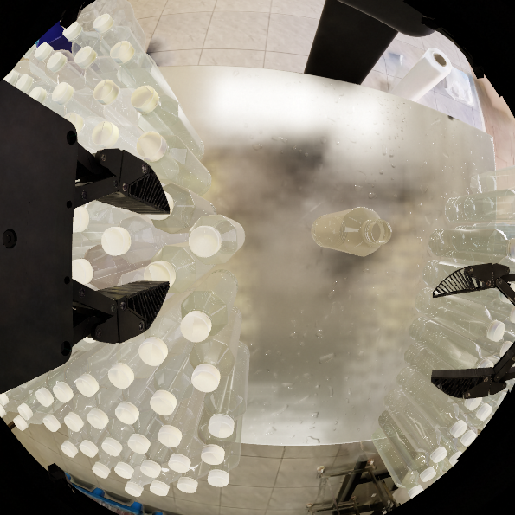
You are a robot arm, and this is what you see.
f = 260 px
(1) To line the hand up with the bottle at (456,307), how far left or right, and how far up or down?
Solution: right: 0.398 m; down: 0.101 m
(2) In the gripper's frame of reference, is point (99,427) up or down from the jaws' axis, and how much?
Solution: down: 0.250 m
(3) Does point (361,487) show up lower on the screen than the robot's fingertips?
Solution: yes
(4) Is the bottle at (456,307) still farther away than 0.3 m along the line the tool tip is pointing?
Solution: no
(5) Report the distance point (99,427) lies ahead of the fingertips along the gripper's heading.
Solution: 0.053 m
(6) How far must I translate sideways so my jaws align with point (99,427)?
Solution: left: 0.142 m
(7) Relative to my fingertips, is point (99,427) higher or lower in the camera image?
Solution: lower
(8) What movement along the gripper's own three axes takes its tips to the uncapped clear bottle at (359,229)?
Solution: right: 0.183 m; up: 0.020 m; forward: 0.082 m
